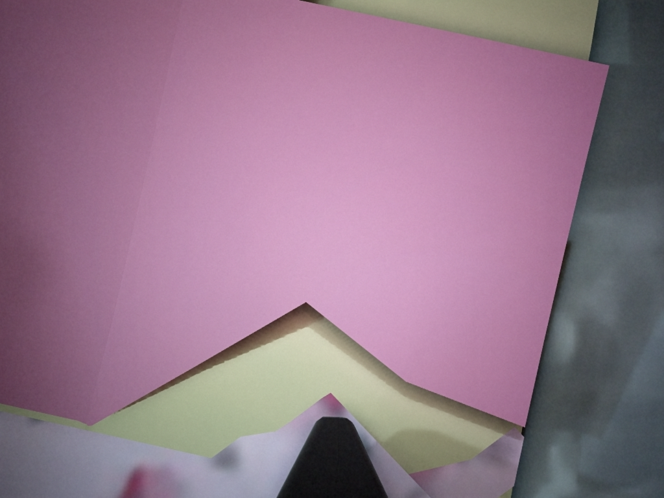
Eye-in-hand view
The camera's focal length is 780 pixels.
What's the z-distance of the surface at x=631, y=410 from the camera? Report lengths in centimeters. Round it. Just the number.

13

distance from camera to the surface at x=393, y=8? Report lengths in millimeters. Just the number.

126

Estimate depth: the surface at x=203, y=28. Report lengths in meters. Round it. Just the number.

0.11

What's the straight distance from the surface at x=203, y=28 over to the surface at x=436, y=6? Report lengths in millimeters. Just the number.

38

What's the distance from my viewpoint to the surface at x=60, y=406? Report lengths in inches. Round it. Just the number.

5

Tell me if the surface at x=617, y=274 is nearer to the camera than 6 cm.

No.

